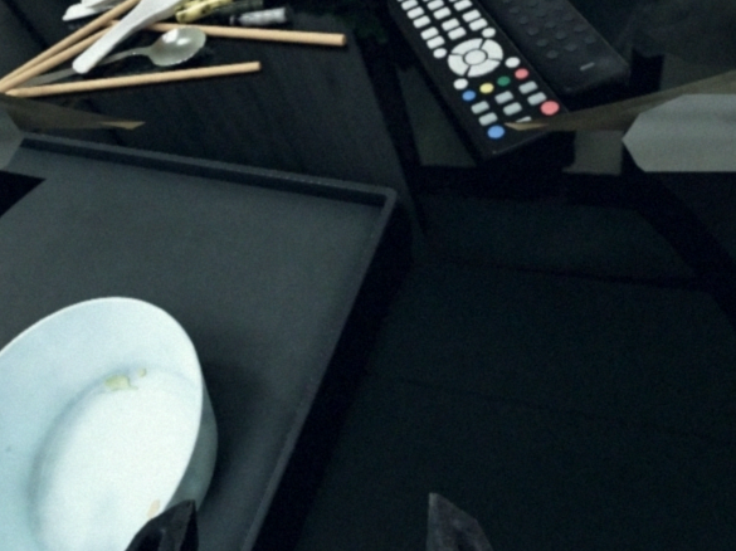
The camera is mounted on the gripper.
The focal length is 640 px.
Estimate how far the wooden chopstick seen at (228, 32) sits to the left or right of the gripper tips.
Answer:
left by 79 millimetres
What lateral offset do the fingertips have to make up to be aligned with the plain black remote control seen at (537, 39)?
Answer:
right by 118 millimetres
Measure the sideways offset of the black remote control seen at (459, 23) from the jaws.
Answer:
right by 77 millimetres
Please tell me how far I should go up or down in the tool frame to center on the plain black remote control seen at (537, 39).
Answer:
up by 74 millimetres
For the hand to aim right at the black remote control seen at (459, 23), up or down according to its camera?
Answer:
up
